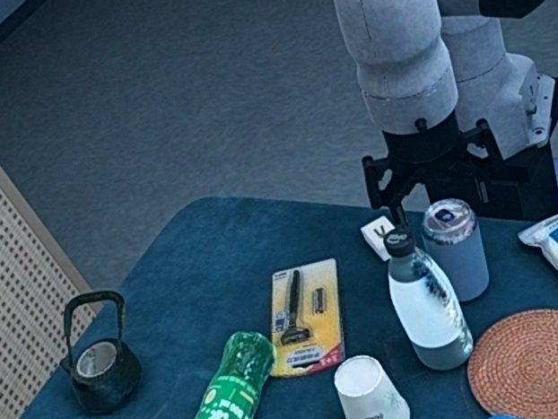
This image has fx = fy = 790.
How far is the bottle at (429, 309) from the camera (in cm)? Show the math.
Physical size ~ 6.5 cm
Endpoints: (401, 321), (456, 298)
Apparent size = sqrt((456 - 401)**2 + (321 - 298)**2) = 60 px
Distance from the camera = focal length * physical size / apparent size = 790 * 6.5 / 60 = 85.6 cm
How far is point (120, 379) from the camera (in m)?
1.037
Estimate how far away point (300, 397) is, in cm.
95.8
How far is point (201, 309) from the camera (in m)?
1.139
